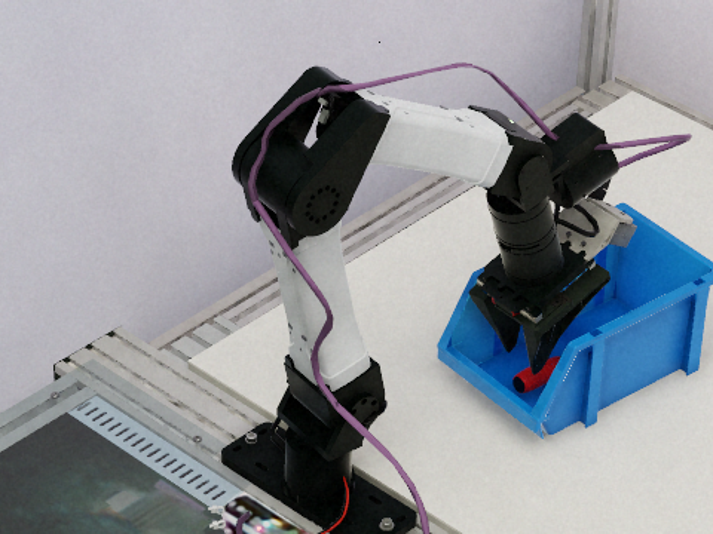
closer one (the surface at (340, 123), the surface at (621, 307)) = the surface at (340, 123)
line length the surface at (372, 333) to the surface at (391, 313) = 0.04 m
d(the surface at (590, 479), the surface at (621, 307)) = 0.27 m
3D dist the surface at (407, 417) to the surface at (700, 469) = 0.29 m
